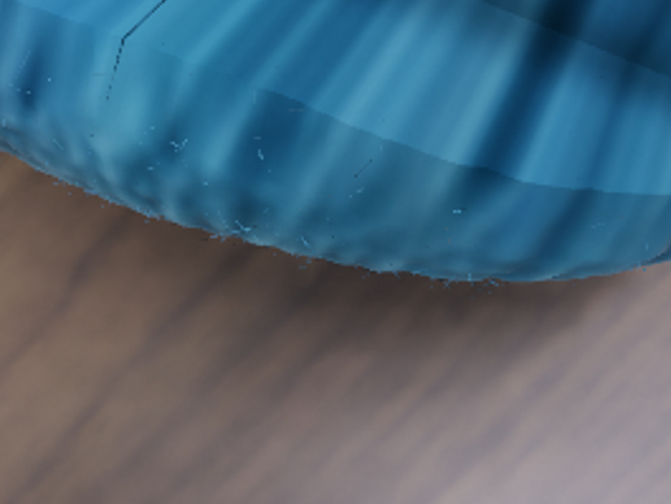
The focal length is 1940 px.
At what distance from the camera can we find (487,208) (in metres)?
0.199

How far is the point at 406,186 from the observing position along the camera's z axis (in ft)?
0.648

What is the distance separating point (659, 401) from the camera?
0.909ft

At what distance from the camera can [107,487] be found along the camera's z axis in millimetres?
271

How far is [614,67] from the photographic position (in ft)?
0.755

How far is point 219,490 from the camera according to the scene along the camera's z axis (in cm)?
27.2

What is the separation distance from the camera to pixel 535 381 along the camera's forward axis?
0.909 feet

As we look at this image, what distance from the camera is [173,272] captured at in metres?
0.279
